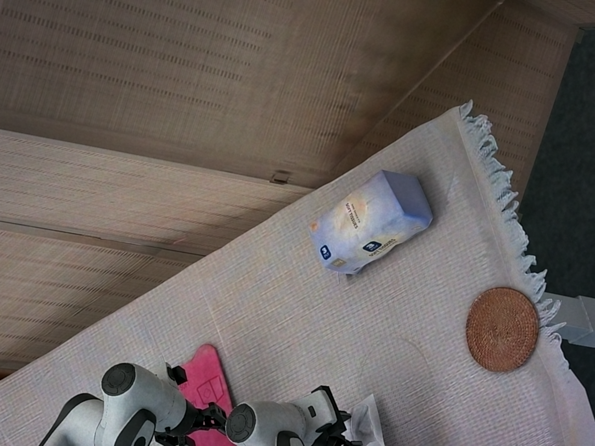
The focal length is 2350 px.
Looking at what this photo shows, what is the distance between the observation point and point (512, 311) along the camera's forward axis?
427.3 centimetres

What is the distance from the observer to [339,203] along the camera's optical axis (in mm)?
4425

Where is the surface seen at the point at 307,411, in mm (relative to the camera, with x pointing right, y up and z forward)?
(19, -337, 4211)

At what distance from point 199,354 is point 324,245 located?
43.1 centimetres

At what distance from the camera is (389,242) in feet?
14.46

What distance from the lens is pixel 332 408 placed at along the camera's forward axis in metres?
4.21

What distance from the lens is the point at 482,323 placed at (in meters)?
4.31

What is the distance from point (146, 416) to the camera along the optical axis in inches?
168.63

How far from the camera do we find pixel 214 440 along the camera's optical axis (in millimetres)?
4636

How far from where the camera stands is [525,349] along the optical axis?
4.25 meters

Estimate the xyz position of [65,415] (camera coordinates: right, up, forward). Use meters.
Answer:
(-0.426, -0.354, 4.328)

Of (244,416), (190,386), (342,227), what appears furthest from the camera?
(190,386)

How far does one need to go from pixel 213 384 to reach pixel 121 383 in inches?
17.15

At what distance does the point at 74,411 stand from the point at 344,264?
0.58m

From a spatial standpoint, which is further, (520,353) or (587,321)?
(587,321)

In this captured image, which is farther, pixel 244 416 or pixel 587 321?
pixel 587 321

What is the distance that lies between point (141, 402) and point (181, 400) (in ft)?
0.40

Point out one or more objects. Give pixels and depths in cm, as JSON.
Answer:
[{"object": "light blue tissue pack", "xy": [386, 221], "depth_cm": 434.9}, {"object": "brown round woven coaster", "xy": [510, 319], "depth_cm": 427.4}, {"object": "translucent plastic bag", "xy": [371, 402], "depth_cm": 441.6}]
